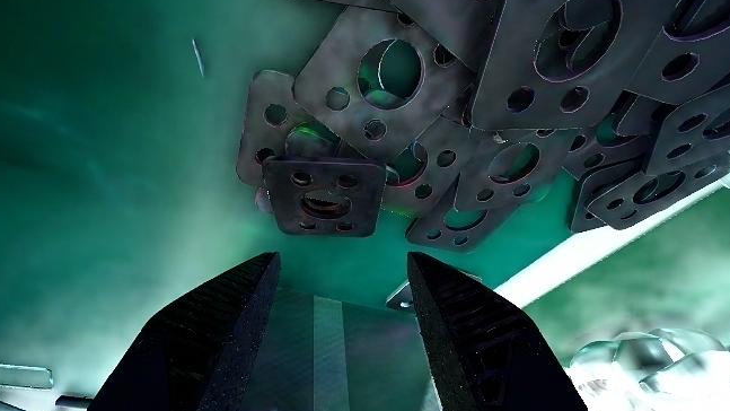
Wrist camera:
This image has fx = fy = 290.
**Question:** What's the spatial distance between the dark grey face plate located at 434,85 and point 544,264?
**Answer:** 6.8in

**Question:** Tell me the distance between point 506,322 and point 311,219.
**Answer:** 3.6in

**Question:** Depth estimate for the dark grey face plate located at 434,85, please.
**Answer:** 4.3in

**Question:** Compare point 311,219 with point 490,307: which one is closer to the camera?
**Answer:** point 490,307

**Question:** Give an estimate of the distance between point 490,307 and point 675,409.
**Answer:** 12.1in

